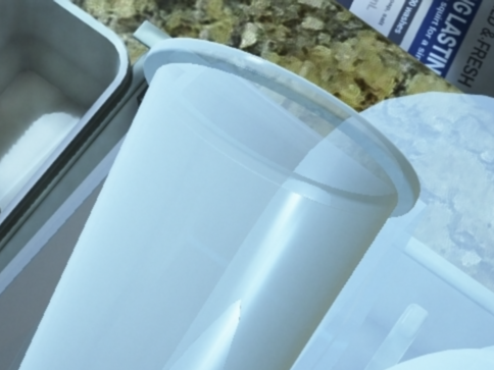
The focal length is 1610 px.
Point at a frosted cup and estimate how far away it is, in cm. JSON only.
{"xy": [234, 232], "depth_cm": 36.7}
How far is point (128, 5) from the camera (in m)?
0.663
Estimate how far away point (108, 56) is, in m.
0.559
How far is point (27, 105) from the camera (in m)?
0.583
